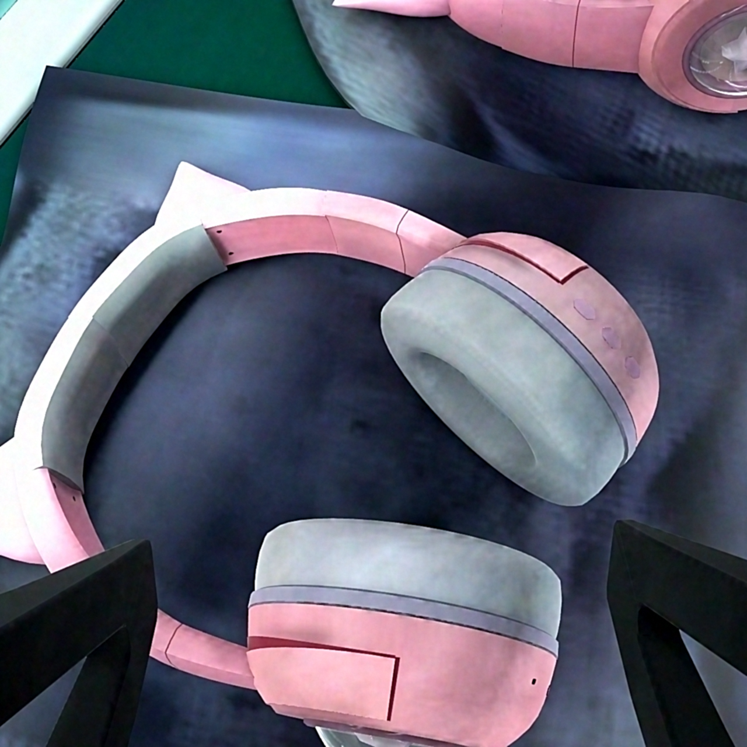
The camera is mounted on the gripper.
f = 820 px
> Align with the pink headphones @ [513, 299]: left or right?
right
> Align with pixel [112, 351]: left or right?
left
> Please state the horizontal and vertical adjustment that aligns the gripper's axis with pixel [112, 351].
left 3.8 inches / down 1.0 inches
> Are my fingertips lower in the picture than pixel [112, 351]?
yes
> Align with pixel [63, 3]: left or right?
left
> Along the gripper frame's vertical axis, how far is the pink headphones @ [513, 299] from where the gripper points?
up 0.4 inches
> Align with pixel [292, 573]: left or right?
left
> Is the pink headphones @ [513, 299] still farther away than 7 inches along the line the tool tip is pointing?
no
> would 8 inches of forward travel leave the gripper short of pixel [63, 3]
yes
